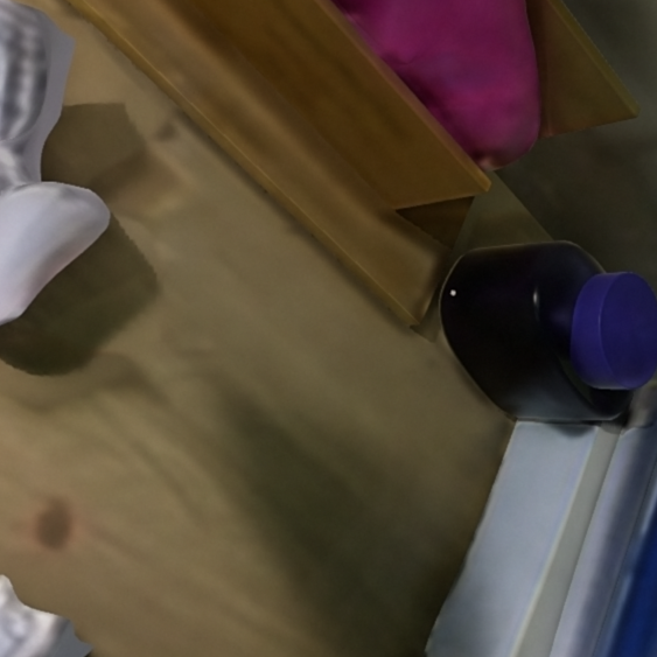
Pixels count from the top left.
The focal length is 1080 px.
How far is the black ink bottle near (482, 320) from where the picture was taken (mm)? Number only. 376
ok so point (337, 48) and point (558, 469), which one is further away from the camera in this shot point (558, 469)
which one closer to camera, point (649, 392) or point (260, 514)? point (260, 514)
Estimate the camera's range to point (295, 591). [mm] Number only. 342
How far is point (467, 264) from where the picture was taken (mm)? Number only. 391
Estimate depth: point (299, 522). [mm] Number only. 344
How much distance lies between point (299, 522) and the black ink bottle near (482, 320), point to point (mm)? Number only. 95
